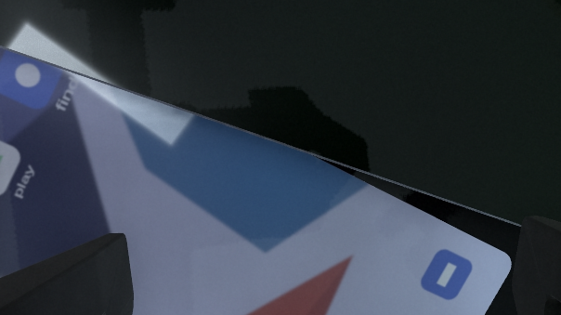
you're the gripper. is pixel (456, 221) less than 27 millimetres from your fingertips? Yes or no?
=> No
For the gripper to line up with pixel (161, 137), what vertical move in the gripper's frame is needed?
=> 7 millimetres up
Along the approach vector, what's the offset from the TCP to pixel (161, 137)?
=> Approx. 34 millimetres
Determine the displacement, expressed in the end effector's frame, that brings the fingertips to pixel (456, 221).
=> 33 millimetres to the right, 19 millimetres down and 44 millimetres forward
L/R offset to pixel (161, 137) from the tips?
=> 32 millimetres to the left
